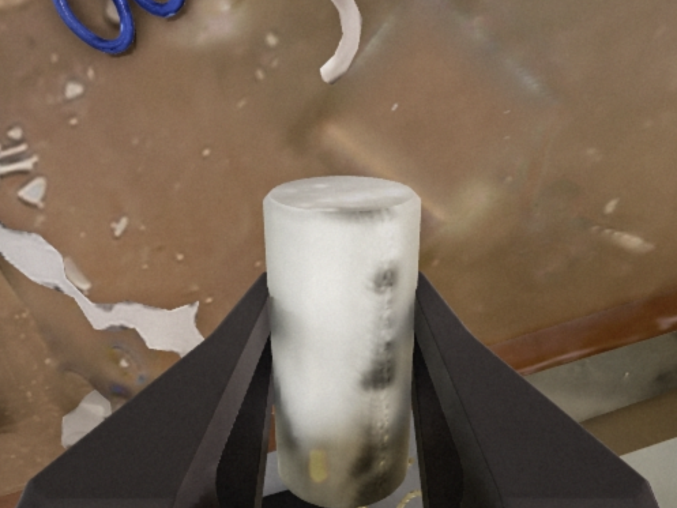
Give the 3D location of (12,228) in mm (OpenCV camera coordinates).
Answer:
(-145, -12, 253)

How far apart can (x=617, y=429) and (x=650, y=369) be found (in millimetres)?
83

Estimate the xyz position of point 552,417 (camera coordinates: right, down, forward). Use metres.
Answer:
(0.031, 0.023, 0.080)

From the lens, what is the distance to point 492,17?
0.711ft

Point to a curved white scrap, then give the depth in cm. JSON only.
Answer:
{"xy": [349, 30], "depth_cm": 21.8}

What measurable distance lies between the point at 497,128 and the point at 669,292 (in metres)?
0.112

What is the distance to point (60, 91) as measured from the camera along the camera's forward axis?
23.1 centimetres

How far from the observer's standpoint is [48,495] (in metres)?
0.067

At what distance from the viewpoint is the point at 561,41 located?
0.719 feet

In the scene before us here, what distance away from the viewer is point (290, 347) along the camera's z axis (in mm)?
120

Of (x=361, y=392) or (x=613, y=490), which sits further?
(x=361, y=392)

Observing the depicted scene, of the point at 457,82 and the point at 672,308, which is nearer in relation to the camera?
the point at 457,82

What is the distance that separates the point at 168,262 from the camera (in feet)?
0.842

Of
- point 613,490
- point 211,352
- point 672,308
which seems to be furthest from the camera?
point 672,308

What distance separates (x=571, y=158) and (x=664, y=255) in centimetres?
6.4

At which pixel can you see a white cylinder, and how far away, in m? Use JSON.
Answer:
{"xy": [342, 270], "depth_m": 0.110}

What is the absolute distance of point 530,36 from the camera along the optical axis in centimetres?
21.9

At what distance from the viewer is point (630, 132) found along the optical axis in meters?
0.231

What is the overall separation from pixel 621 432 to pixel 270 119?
0.635 metres
